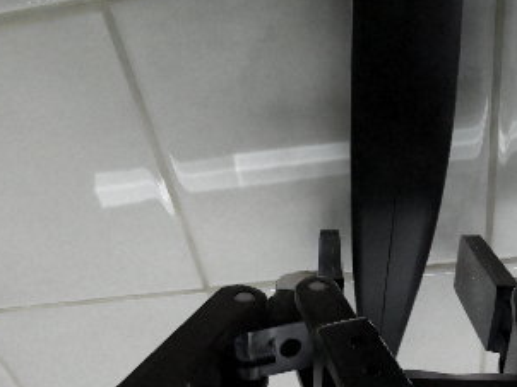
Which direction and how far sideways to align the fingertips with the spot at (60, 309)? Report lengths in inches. left by 5.5 inches
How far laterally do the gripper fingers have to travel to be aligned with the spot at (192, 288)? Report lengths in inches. left by 3.1 inches
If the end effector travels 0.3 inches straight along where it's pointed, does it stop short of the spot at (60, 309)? yes
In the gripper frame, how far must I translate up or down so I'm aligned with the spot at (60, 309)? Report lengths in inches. down by 1.4 inches
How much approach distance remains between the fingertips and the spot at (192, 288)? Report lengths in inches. 0.6 inches
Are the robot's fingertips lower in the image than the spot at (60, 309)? no
